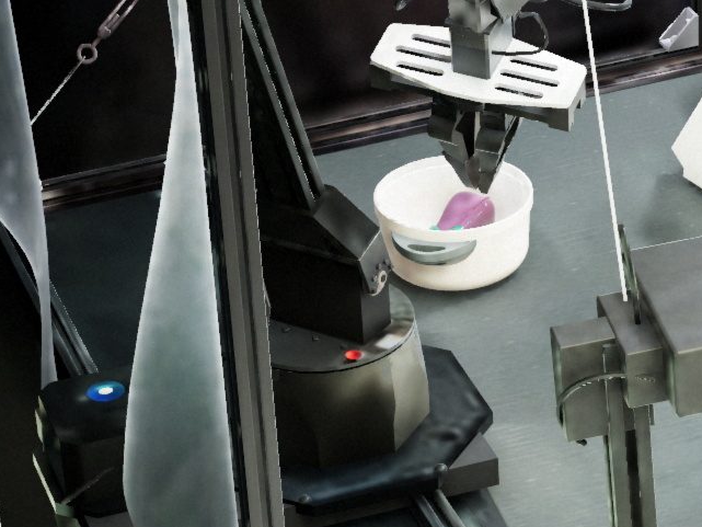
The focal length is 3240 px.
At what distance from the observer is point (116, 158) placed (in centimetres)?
254.9

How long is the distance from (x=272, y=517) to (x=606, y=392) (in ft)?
0.953

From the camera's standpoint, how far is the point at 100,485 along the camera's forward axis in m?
2.100

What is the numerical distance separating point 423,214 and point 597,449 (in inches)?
13.02

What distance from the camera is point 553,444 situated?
2194 mm

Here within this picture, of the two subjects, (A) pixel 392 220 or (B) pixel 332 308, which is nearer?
(B) pixel 332 308

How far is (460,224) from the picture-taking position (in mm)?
2407

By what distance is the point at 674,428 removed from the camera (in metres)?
2.201

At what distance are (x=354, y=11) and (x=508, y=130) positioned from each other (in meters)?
0.297

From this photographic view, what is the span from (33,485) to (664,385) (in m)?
1.213

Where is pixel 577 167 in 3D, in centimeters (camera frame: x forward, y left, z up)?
(253.1, -17.7, 7.5)

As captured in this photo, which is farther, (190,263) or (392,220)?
(392,220)

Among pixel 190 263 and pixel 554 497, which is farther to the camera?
pixel 554 497

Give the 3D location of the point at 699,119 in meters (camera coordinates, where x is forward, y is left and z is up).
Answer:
(2.451, -0.264, 0.109)

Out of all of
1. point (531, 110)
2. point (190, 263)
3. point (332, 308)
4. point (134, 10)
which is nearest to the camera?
point (190, 263)

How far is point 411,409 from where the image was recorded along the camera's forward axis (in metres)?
2.144

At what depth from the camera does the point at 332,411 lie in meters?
2.102

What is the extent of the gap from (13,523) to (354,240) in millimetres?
723

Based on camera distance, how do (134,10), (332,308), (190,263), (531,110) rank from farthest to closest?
(134,10)
(531,110)
(332,308)
(190,263)

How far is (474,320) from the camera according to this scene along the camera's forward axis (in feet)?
7.679

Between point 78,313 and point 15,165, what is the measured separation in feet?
0.898

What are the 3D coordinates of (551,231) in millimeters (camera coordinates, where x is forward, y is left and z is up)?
(2445, -151, 24)

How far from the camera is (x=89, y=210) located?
8.275ft
